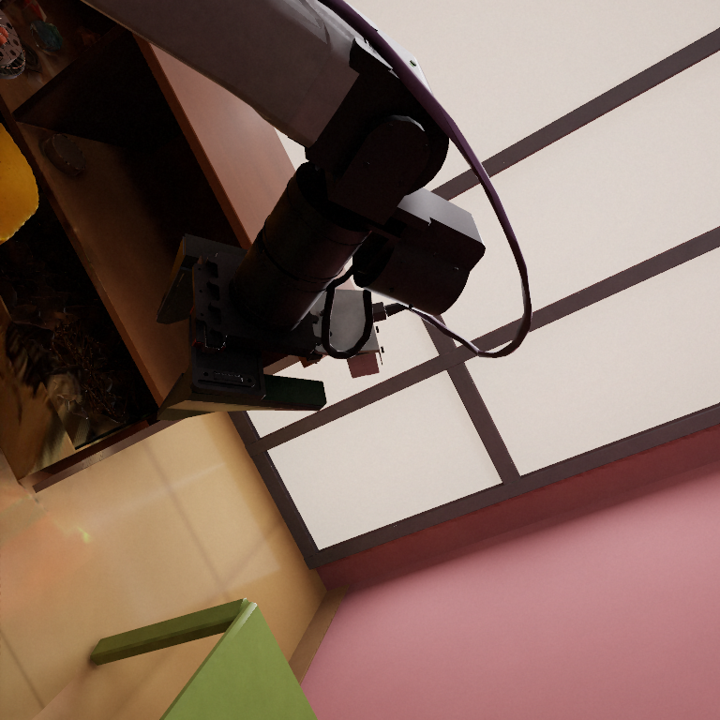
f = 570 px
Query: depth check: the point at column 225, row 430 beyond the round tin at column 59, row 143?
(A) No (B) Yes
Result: (B) Yes
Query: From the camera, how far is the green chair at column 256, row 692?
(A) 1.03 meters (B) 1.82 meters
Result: (A) 1.03 meters
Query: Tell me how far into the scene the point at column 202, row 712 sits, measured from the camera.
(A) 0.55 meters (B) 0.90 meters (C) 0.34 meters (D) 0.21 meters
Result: (B) 0.90 meters
